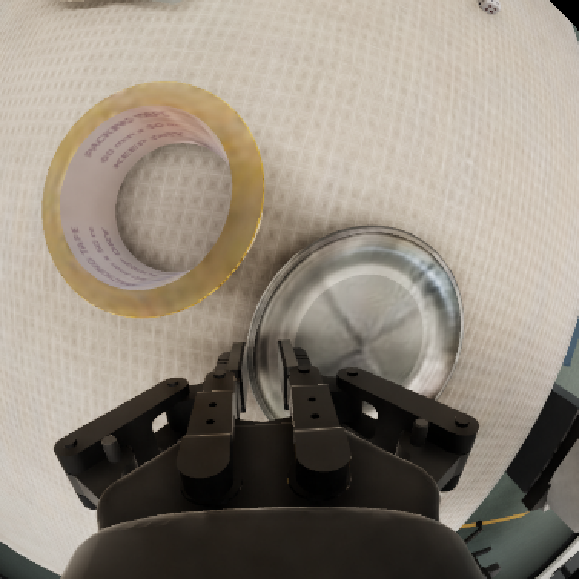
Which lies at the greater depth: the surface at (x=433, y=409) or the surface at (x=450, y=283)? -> The surface at (x=450, y=283)
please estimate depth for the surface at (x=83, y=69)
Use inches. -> 4.9 inches
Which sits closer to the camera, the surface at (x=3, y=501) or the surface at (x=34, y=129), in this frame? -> The surface at (x=34, y=129)
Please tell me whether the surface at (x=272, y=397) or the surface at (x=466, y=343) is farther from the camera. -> The surface at (x=466, y=343)
